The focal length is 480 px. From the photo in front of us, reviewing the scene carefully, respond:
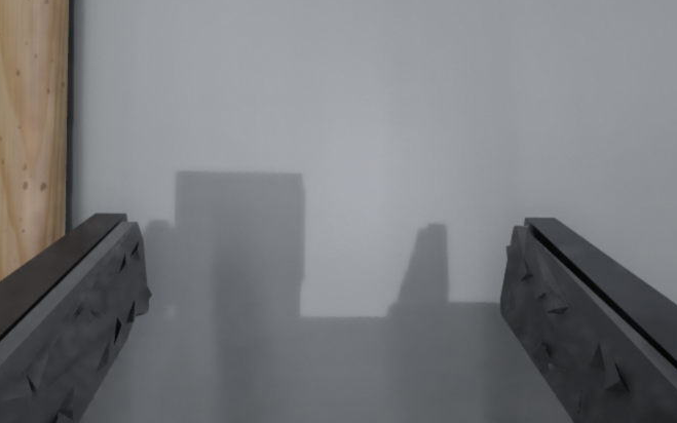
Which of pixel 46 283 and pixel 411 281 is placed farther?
pixel 411 281

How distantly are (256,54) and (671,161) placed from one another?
0.100 metres

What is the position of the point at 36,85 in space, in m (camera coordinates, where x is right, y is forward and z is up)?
(-0.062, 0.097, 0.026)

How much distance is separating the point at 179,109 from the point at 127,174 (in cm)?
1.9

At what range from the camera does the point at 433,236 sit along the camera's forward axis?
0.112 metres

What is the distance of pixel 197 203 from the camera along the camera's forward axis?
0.358 feet

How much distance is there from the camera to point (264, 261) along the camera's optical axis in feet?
0.361

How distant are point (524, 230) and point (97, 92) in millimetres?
95

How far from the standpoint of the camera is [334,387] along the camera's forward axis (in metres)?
0.111

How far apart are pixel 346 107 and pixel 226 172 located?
0.103 ft

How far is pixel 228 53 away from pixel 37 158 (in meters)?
0.046

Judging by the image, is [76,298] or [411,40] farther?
[411,40]

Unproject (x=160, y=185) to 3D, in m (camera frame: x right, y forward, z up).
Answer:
(-0.041, 0.109, 0.006)

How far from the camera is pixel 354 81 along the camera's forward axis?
111 mm

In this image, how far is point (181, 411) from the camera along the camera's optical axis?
109mm

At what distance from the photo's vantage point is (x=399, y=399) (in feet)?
0.366

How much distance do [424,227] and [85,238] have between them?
0.073 meters

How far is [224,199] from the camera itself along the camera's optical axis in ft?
0.359

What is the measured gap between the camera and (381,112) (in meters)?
0.111

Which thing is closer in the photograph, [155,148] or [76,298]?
[76,298]

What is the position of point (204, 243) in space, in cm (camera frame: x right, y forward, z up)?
(-3.0, 10.9, -0.7)
